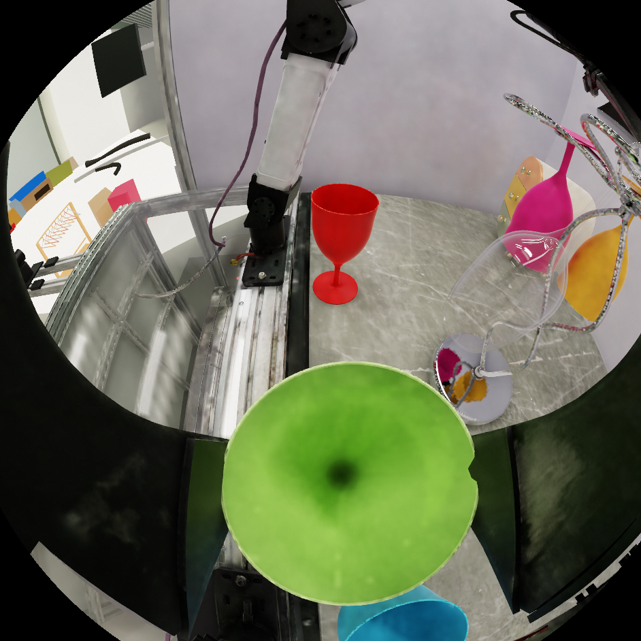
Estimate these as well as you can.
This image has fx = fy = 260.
Prompt: Is the silver wine glass rack located at (473, 398) farther from the camera than the green wine glass located at (356, 511)?
Response: yes

Prompt: Looking at this photo, what's the depth of the spot at pixel (395, 431) in inches?
Response: It's 4.9 in away.

Prompt: Say the depth of the clear wine glass located at (531, 282). I need it in inches.
Response: About 4.2 in from the camera.

Prompt: The red wine glass located at (336, 224) and the spot at pixel (337, 323): which one is nearer to the camera?
Response: The red wine glass located at (336, 224) is closer.

Prompt: Let me know the depth of the spot at pixel (469, 439). I need it in inches.
Response: 2.7 in from the camera.

Prompt: the camera and the spot at pixel (207, 442) more than 4.2 in apart?
Response: no

Prompt: the depth at the spot at pixel (547, 184) in inches?
Response: Around 6.8 in.

Prompt: please estimate depth for the spot at pixel (402, 335)
I need it in inches.
Response: It's about 14.8 in away.

